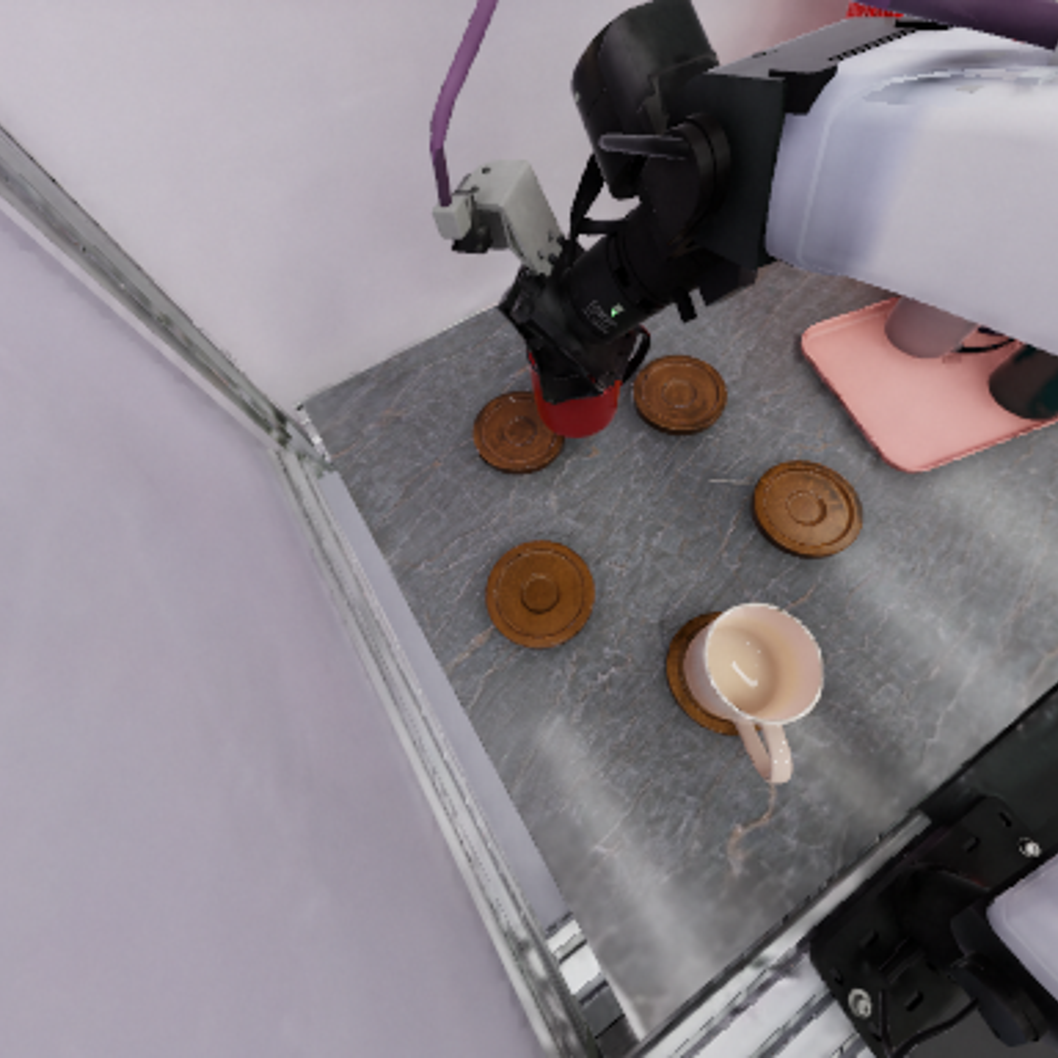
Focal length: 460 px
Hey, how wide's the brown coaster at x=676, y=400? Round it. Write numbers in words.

eleven centimetres

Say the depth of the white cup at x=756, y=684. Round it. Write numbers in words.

forty-two centimetres

